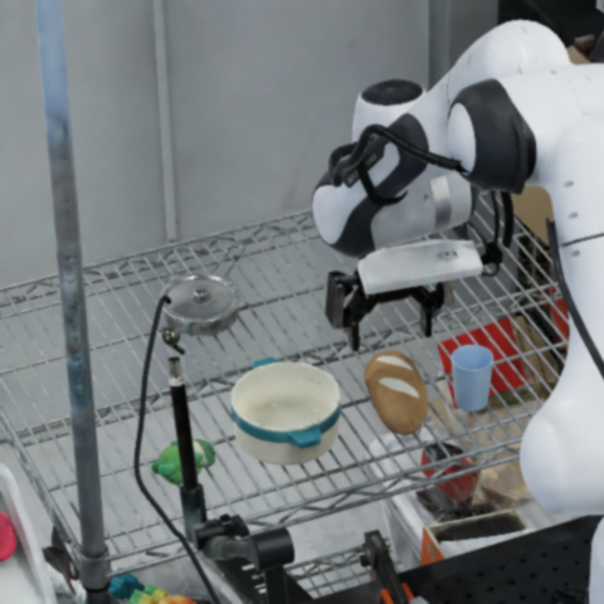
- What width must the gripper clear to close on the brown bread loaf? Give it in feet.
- ~0.2 feet.
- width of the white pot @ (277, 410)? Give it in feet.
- ~0.4 feet.
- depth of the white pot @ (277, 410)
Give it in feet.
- ~11.1 feet.
